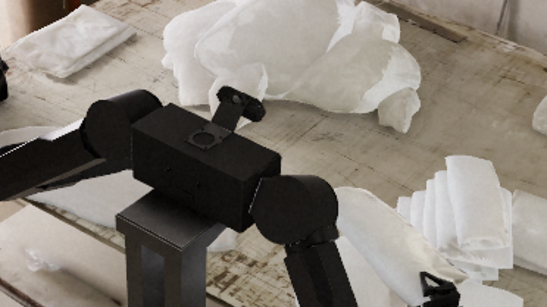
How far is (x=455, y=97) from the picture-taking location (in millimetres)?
3207

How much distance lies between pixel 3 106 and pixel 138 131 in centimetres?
134.3

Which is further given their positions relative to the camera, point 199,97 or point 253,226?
point 199,97

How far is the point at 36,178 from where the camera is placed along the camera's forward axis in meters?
2.043

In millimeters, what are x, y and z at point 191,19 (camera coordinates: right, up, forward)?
(-253, 417, 3108)

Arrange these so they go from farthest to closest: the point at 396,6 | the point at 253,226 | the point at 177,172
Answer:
the point at 396,6 > the point at 253,226 > the point at 177,172

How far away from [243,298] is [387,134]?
85.1cm

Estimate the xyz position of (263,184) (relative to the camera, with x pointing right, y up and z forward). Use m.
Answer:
(-0.016, -0.053, 1.713)

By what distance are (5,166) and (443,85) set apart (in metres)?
1.644

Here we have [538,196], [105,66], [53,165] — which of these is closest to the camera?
[53,165]

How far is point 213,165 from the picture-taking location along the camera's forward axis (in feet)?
5.658

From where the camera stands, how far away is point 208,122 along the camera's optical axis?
183.1 cm

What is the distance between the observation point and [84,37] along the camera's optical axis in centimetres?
330.3

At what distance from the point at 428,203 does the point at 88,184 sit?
0.919m

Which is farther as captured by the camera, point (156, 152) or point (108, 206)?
point (108, 206)

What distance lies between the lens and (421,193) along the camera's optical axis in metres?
2.588

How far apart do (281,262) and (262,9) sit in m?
0.866

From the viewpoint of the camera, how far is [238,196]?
1.713m

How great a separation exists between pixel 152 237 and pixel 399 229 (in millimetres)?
606

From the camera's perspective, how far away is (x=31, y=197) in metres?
2.657

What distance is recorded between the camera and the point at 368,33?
10.184ft

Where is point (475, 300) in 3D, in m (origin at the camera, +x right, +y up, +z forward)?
(0.453, -0.330, 2.187)

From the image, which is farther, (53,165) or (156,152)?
(53,165)
